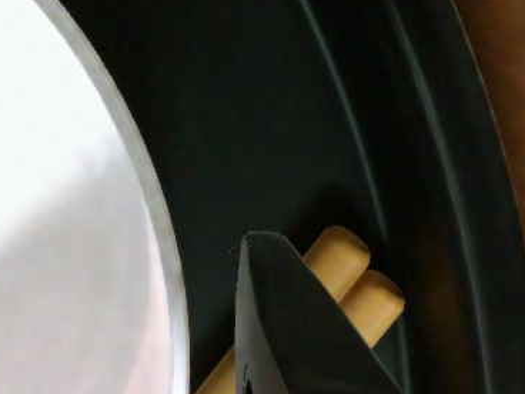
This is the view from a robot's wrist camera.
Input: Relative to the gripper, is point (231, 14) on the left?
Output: no
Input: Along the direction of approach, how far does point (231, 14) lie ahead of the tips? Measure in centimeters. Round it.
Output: 6
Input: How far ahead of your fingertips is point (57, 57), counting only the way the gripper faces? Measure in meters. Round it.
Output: 0.06
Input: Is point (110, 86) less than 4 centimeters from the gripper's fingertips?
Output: yes
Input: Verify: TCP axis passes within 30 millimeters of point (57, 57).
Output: yes
